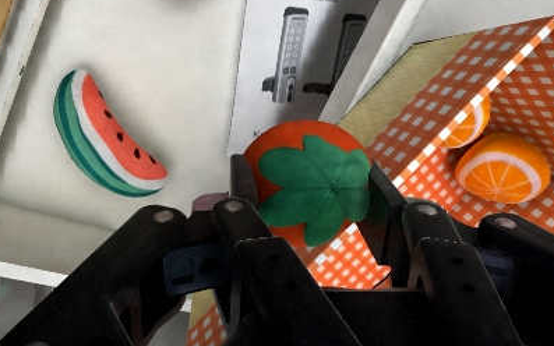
sensor-to-spot at pixel <334, 102> distance (cm) = 33.8
sensor-to-spot at pixel <113, 46> distance (cm) = 39.2
closest between the orange slice toy at <494, 172> and the watermelon plush toy at <130, 176> = orange slice toy
larger camera distance the spot at pixel <395, 162> or the spot at pixel <271, 84> = spot at pixel <271, 84>
straight-line distance the orange slice toy at <494, 172> to the watermelon plush toy at <130, 176> (cm) = 27.9
the spot at pixel <25, 124> camera depth (cm) = 39.1
3D distance between the spot at pixel <113, 46> and the spot at pixel <177, 180> (cm) = 15.0
